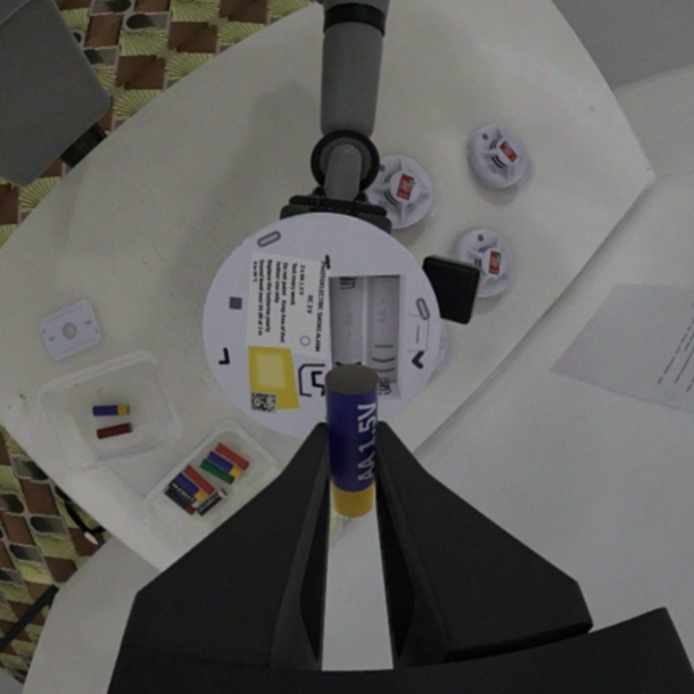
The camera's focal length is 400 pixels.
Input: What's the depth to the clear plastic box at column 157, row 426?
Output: The camera is 471 mm from the clear plastic box at column 157, row 426.
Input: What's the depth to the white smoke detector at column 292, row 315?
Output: The camera is 154 mm from the white smoke detector at column 292, row 315.
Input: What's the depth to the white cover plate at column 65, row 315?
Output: The camera is 419 mm from the white cover plate at column 65, row 315.
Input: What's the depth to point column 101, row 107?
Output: The camera is 380 mm from point column 101, row 107.
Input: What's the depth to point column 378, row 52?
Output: The camera is 320 mm from point column 378, row 52.
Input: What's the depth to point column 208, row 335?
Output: The camera is 156 mm from point column 208, row 335.
